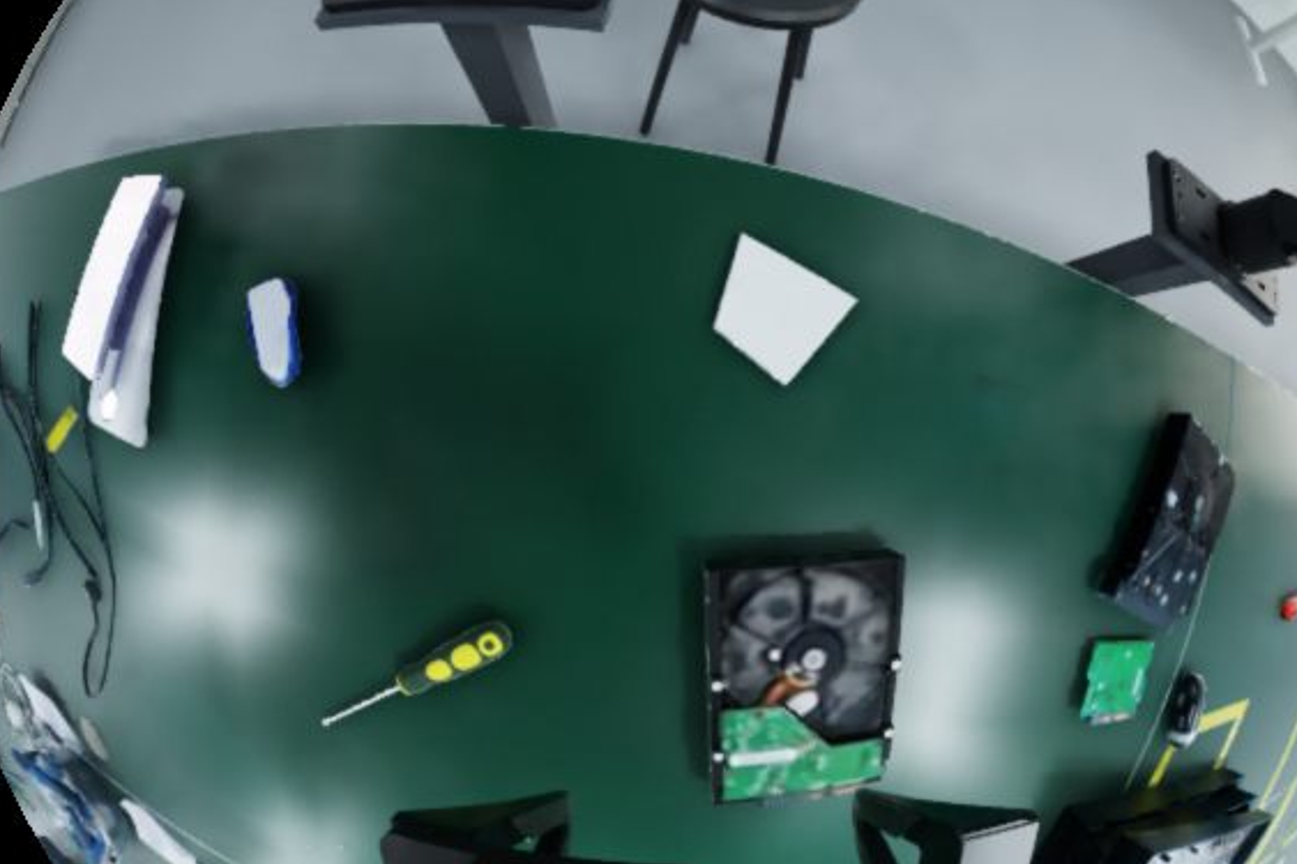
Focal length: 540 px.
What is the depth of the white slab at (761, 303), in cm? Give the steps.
Real size ≈ 5.6 cm
Edges: (727, 281), (820, 343)
Apparent size = √((820 - 727)² + (343 - 281)²) = 112 px
Depth = focal length × real size / apparent size = 540 × 5.6 / 112 = 27.0 cm
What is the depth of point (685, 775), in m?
0.274
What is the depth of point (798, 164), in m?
1.022
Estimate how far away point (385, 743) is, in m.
0.254
